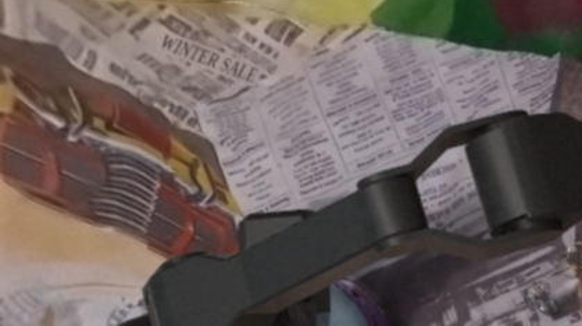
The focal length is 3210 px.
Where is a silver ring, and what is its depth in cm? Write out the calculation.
Pixel: (536, 293)
Opposite edges: (532, 283), (550, 316)
Size in pixels = sqrt((550 - 532)^2 + (316 - 283)^2) = 38 px
Real size ≈ 2.9 cm
Depth = focal length * real size / size in pixels = 3210 * 2.9 / 38 = 245.0 cm
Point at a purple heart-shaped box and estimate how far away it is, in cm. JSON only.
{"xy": [371, 307], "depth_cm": 240.5}
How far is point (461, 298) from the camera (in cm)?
238.2
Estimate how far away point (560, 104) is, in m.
2.367
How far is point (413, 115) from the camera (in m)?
2.428
